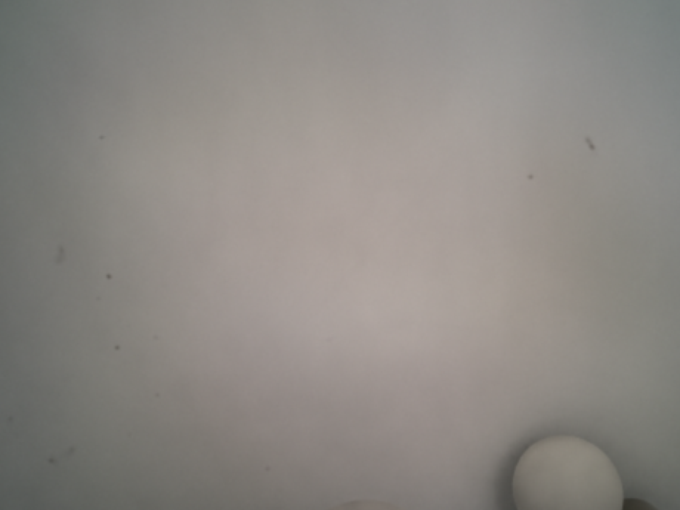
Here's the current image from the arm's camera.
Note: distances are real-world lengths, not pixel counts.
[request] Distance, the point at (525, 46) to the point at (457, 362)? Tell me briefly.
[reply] Somewhere around 123 mm.
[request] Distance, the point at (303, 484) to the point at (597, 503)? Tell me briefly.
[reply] Somewhere around 116 mm.
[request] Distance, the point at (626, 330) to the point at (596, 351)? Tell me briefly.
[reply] Somewhere around 14 mm.
